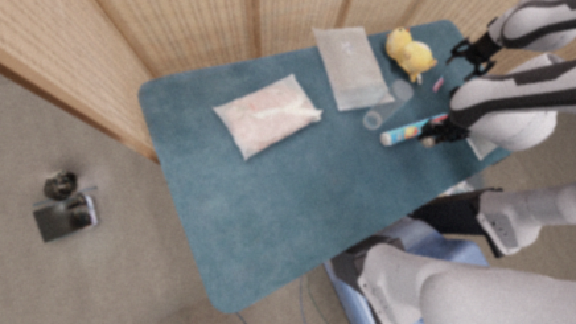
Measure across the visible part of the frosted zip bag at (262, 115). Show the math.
Real span ~ 27.3 cm
Edges: (231, 132), (304, 93)
Apparent span = sqrt((304 - 231)**2 + (132 - 93)**2) = 83 px
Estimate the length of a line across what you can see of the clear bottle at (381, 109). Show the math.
Real span ~ 19.6 cm
Edges: (365, 126), (408, 83)
Apparent span = sqrt((408 - 365)**2 + (126 - 83)**2) = 61 px
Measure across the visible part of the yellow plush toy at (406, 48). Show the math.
Real span ~ 20.0 cm
Edges: (392, 31), (425, 71)
Apparent span = sqrt((425 - 392)**2 + (71 - 31)**2) = 52 px
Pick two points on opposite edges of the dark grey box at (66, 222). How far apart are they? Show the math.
Real span ~ 17.7 cm
Edges: (60, 202), (71, 235)
Apparent span = sqrt((71 - 60)**2 + (235 - 202)**2) = 35 px
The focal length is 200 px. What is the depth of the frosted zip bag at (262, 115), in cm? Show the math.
Depth = focal length * real span / apparent span = 200 * 27.3 / 83 = 65.8 cm
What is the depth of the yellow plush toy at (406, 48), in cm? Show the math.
Depth = focal length * real span / apparent span = 200 * 20.0 / 52 = 76.9 cm
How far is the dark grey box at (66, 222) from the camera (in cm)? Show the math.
Depth = focal length * real span / apparent span = 200 * 17.7 / 35 = 101.1 cm
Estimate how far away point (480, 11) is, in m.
1.050
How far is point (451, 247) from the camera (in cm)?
70.0
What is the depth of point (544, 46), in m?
0.527
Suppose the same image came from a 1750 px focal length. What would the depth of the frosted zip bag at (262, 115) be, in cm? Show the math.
Depth = focal length * real span / apparent span = 1750 * 27.3 / 83 = 575.6 cm
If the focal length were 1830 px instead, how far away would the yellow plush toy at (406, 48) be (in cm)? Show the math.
Depth = focal length * real span / apparent span = 1830 * 20.0 / 52 = 703.8 cm
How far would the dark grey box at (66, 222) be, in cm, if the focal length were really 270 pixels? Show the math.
Depth = focal length * real span / apparent span = 270 * 17.7 / 35 = 136.5 cm
